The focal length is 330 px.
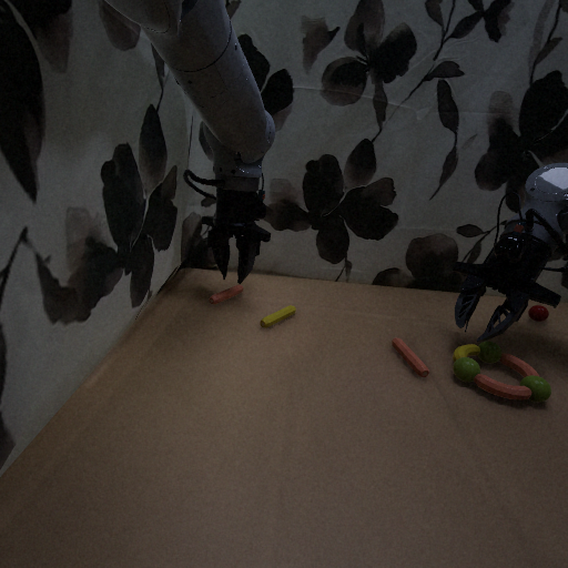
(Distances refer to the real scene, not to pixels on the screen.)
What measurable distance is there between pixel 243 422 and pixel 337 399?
121 mm

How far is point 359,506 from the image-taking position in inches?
11.27

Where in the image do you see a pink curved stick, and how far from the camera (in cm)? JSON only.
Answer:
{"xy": [497, 391], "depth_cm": 43.1}

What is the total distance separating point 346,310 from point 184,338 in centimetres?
31.4

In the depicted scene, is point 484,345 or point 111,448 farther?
point 484,345

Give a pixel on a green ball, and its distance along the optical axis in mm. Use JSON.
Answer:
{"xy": [541, 387], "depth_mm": 427}

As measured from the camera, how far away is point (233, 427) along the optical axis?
0.351 m

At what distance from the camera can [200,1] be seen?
0.920ft

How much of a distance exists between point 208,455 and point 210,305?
0.320 m

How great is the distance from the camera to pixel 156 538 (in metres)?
0.247

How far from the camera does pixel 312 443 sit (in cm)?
34.3

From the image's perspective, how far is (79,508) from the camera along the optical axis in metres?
0.261

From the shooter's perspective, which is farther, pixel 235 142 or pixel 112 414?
pixel 235 142

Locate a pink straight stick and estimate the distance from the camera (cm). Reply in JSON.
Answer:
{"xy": [406, 354], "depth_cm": 49.6}

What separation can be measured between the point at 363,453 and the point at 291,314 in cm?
28.8

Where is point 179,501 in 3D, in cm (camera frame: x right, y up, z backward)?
(-8.7, -18.1, -27.4)

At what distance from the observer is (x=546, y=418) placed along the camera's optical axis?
416 millimetres

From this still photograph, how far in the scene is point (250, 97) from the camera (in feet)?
1.321

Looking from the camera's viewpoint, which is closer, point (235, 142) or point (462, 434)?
point (462, 434)

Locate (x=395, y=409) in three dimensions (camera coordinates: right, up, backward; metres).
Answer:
(0.136, -0.154, -0.402)
